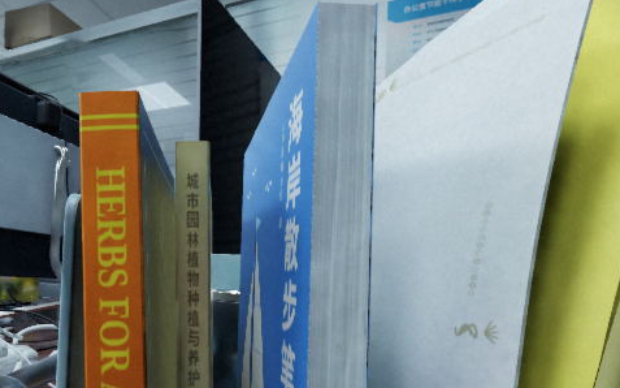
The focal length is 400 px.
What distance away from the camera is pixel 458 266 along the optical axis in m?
0.15

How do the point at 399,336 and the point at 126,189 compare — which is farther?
the point at 399,336

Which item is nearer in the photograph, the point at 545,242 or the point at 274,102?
the point at 545,242

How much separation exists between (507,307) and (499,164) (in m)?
0.05

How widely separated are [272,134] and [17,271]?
2.781 ft

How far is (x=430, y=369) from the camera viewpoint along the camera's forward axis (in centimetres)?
15.1

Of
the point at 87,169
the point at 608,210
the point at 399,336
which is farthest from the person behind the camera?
the point at 399,336

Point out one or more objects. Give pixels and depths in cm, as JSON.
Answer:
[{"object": "cream yellow book", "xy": [200, 333], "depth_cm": 13.8}, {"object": "thick book", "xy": [335, 56], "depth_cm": 12.9}]

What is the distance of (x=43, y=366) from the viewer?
345 millimetres

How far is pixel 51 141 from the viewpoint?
2.763 ft

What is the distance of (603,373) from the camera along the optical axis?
0.417 feet

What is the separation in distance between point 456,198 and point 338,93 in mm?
64

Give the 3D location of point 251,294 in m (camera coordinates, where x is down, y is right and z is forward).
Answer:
(0.055, -0.034, 0.213)

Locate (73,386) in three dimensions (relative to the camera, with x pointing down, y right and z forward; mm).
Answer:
(71, -88, 125)

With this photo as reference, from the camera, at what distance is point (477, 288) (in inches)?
5.71

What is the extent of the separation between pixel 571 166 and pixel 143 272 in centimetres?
14.4

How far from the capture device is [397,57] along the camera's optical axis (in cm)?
156.7

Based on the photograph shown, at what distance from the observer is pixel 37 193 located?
0.78 metres
